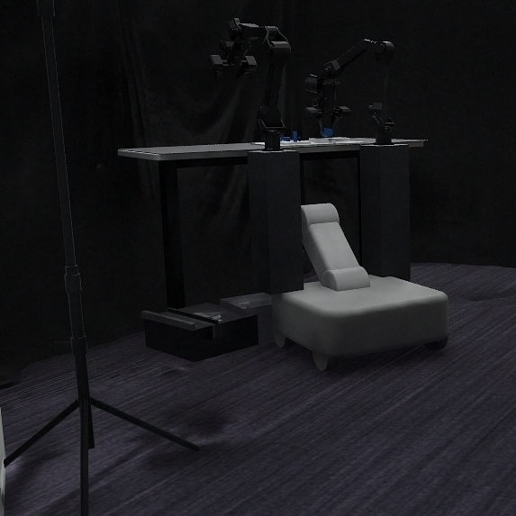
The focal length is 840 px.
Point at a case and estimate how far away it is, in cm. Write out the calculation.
Position in the image: (209, 340)
Edge pixels: (145, 339), (257, 325)
Span in pixels = √((257 − 145)² + (339 − 325)²) = 113 px
Actual span ≈ 43.9 cm
Distance from the camera = focal length × actual span ÷ span in pixels = 840 × 43.9 ÷ 113 = 326.3 cm
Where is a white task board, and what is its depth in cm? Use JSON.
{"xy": [336, 141], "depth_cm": 357.3}
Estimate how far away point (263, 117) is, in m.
3.033
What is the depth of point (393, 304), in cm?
290.8
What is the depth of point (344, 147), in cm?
343.6
